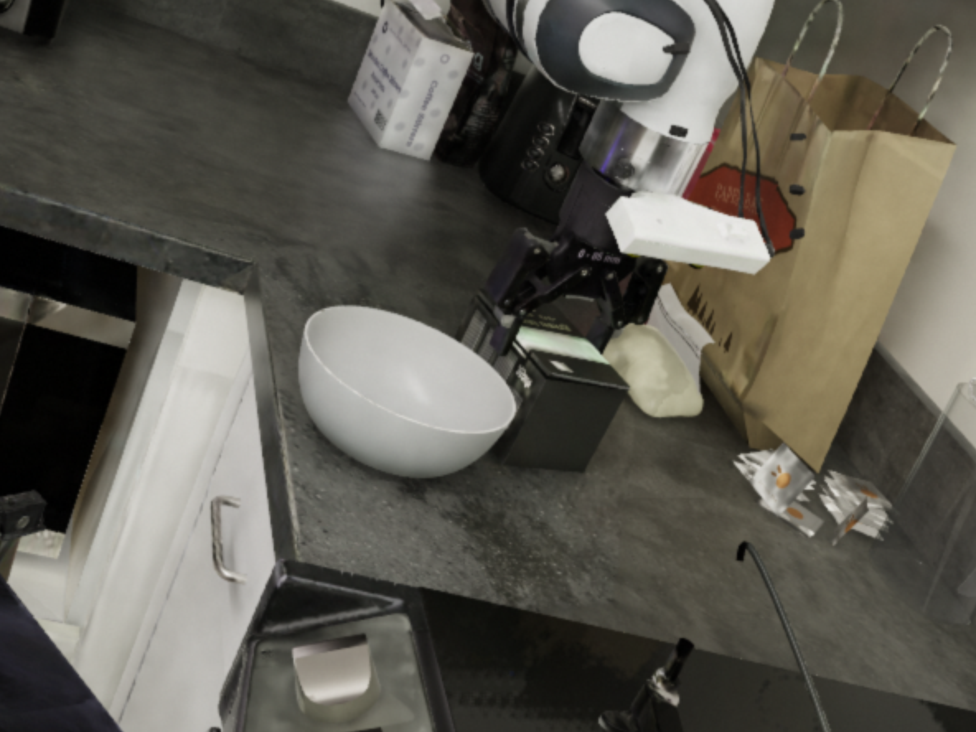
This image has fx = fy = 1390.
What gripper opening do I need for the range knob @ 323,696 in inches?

1.9 inches

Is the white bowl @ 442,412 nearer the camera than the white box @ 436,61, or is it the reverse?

the white bowl

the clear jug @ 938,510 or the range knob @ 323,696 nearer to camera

the range knob

